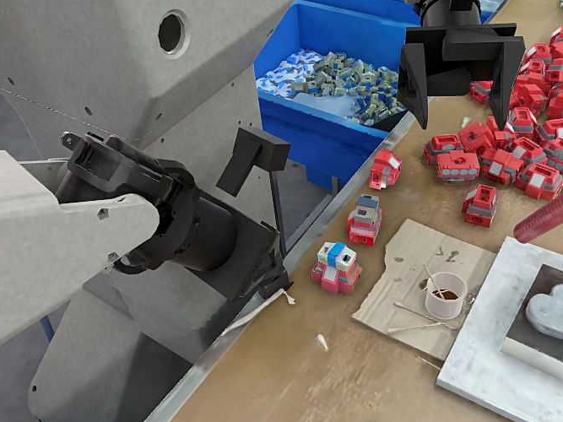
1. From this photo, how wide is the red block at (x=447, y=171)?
5.2 centimeters
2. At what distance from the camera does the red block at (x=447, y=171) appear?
67.1 centimeters
